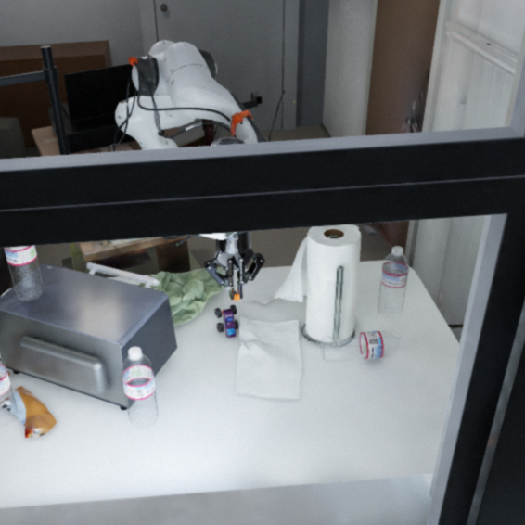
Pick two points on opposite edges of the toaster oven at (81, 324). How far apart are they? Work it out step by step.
True size: about 41.8 cm
Opposite edges: (0, 297), (171, 355)
Apparent size = sqrt((171 - 0)^2 + (355 - 297)^2) = 181 px
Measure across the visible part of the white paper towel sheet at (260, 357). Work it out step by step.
True size: about 15.4 cm
Opposite edges: (237, 356), (301, 360)
Apparent size = sqrt((301 - 237)^2 + (360 - 356)^2) = 64 px
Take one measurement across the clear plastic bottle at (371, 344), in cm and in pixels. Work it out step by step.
True size: about 19.6 cm
Opposite edges: (321, 349), (403, 342)
Apparent size = sqrt((403 - 321)^2 + (349 - 342)^2) = 82 px
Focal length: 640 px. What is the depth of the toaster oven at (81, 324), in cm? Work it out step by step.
Depth = focal length * true size / apparent size = 640 * 41.8 / 181 = 147.8 cm
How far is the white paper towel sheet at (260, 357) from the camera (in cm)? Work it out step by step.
Depth = focal length * true size / apparent size = 640 * 15.4 / 64 = 154.0 cm
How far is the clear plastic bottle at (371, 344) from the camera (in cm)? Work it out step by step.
Depth = focal length * true size / apparent size = 640 * 19.6 / 82 = 153.0 cm
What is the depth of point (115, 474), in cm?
127.8
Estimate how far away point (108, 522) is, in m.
1.143
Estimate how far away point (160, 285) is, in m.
1.746
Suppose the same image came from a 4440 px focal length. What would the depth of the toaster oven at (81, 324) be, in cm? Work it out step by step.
Depth = focal length * true size / apparent size = 4440 * 41.8 / 181 = 1025.4 cm
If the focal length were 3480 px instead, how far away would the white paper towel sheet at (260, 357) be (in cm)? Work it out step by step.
Depth = focal length * true size / apparent size = 3480 * 15.4 / 64 = 837.4 cm
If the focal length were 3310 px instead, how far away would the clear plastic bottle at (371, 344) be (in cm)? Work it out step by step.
Depth = focal length * true size / apparent size = 3310 * 19.6 / 82 = 791.2 cm
